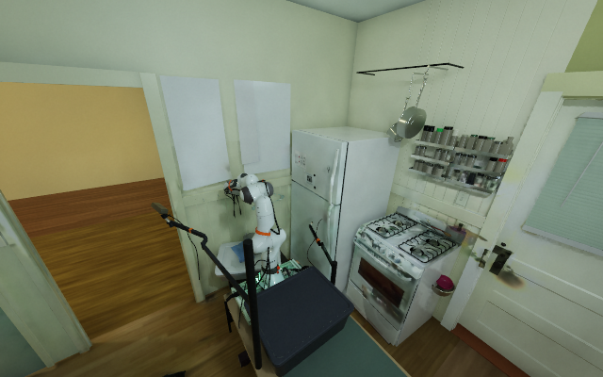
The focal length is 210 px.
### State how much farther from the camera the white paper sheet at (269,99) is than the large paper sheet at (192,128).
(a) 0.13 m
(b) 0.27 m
b

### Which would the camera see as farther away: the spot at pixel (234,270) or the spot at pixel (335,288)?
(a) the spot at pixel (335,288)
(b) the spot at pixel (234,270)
b

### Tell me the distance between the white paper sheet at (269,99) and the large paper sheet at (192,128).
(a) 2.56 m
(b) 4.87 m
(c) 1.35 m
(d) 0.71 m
d

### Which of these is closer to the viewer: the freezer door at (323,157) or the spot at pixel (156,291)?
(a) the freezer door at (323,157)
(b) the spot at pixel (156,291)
a

